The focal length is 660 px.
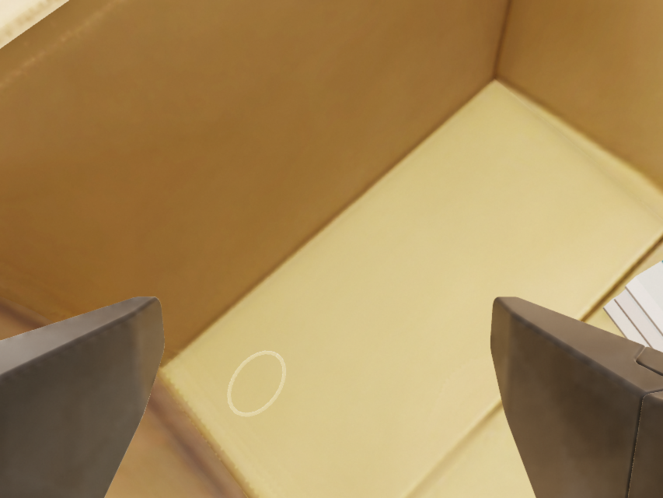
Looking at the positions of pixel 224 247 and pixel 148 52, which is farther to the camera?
pixel 224 247

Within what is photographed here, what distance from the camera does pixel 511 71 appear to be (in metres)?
0.44

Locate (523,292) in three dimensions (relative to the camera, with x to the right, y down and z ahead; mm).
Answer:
(119, 27, 403)

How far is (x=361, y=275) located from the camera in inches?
16.31

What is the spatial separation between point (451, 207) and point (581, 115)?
3.99 inches

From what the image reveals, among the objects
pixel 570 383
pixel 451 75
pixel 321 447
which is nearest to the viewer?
pixel 570 383

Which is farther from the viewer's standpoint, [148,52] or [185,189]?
[185,189]

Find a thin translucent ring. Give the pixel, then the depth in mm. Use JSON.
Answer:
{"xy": [284, 375], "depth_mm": 388}

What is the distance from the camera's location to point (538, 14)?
387 mm

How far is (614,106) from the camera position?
15.14 inches

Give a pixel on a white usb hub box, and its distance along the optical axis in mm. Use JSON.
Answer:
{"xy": [633, 335], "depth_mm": 375}

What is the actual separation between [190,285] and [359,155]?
0.12m

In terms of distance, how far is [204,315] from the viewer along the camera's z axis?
0.39m

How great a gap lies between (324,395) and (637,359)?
0.32 m

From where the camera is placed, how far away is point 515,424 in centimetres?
10.2

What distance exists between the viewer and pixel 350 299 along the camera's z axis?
40.9cm

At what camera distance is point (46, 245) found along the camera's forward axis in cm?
26.2

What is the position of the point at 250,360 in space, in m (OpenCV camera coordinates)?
(-0.049, 0.067, 0.398)

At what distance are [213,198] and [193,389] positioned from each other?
0.14 meters
